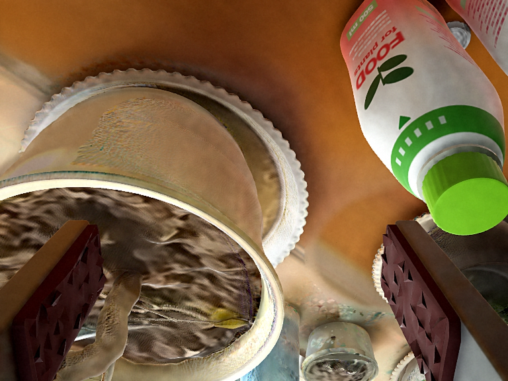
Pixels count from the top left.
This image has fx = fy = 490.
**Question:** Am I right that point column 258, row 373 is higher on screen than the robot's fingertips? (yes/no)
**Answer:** No

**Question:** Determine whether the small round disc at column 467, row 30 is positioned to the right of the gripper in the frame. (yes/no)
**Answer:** Yes

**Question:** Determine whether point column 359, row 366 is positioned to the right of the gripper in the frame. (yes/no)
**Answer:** Yes

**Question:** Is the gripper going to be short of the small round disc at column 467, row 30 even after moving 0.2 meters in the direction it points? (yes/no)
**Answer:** Yes

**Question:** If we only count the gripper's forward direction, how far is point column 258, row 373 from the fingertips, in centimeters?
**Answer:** Around 27.2 centimeters

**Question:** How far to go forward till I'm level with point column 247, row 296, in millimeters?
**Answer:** Around 177 millimeters

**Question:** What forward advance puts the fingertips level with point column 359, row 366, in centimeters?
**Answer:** Around 31.6 centimeters

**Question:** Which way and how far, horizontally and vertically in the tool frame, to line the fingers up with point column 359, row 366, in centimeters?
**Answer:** Right: 11.3 centimeters, down: 29.0 centimeters

